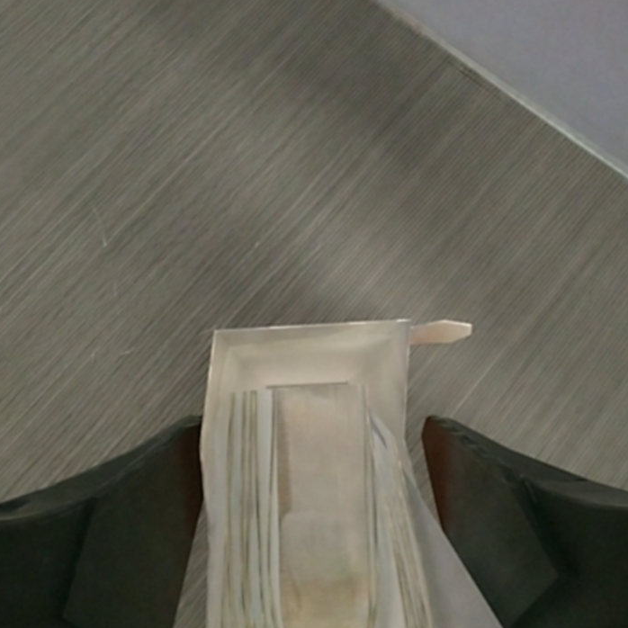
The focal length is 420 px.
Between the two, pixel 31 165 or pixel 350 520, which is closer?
pixel 350 520

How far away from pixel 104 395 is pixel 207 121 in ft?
0.603

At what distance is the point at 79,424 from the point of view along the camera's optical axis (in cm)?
24.0

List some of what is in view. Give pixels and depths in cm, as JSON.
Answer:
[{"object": "beige coffee filters", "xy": [318, 564], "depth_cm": 11.6}]

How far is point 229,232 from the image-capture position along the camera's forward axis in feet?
0.879

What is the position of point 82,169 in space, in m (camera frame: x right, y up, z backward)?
(-0.146, 0.090, -0.282)

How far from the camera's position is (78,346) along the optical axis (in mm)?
252

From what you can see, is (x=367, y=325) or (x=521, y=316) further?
(x=521, y=316)

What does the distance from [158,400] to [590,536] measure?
0.223 m

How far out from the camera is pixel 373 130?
28.3 centimetres

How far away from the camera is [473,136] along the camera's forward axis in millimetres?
280

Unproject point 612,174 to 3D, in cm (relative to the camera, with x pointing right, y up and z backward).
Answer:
(18.8, 8.6, -27.0)

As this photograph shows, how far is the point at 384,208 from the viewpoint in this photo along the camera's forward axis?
26.9 centimetres

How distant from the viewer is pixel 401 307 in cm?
25.2

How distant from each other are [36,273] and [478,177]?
0.278 meters

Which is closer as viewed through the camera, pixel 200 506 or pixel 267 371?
pixel 200 506

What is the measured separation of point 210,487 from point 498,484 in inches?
3.20

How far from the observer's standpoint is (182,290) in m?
0.259
